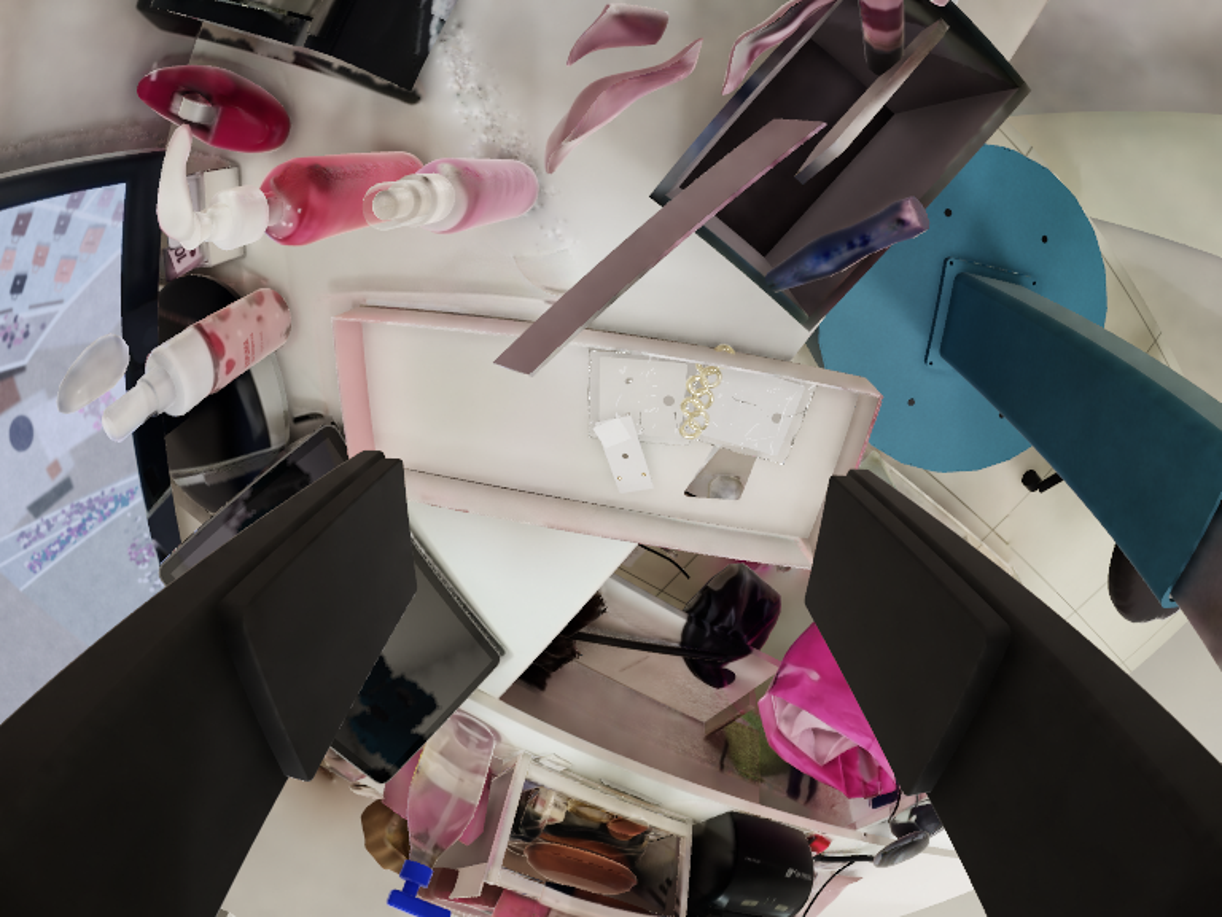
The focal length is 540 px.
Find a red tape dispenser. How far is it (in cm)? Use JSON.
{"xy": [185, 89], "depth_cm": 21.4}
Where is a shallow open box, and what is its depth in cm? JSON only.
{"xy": [385, 355], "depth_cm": 32.7}
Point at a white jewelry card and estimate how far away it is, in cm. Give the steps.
Location: (653, 387)
Opposite edges: (587, 392), (680, 401)
Size in the image = √((680 - 587)² + (401 - 392)²) = 93 px
Physical size ≈ 5.5 cm
Depth = focal length · physical size / size in the image = 540 · 5.5 / 93 = 31.9 cm
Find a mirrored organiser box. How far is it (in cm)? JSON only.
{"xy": [815, 109], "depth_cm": 18.8}
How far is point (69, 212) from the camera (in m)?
0.166
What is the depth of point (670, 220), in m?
0.102
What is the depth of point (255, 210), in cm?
15.0
